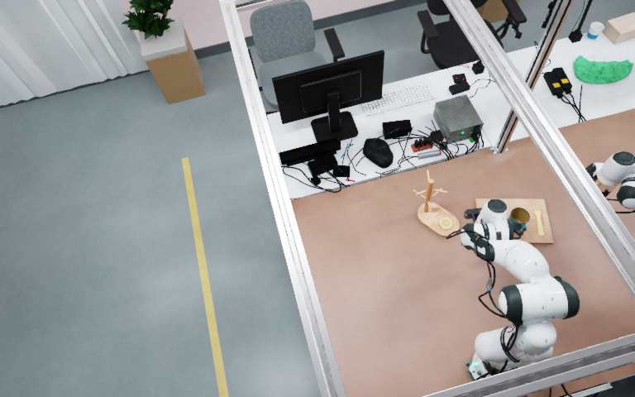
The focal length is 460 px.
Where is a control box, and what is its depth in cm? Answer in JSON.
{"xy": [451, 116], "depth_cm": 242.0}
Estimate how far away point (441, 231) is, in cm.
220.4
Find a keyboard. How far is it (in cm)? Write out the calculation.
Position in the image: (408, 99)
Edges: (362, 107), (432, 89)
Span in pixels = √((432 − 362)² + (107 − 89)²) = 72 px
Real span ≈ 41.7 cm
Depth = focal length × real span / span in pixels = 460 × 41.7 / 72 = 266.4 cm
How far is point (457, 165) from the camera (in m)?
2.397
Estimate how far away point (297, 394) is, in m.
2.595
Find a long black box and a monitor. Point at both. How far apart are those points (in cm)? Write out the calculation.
Long black box: at (303, 155), depth ≈ 244.1 cm
Monitor: at (341, 90), depth ≈ 232.3 cm
Offset across the image ≈ 37.6 cm
Depth offset = 244.1 − 232.3 = 11.8 cm
Straight-line distance = √(offset across the image² + depth offset²) = √(37.6² + 11.8²) = 39.4 cm
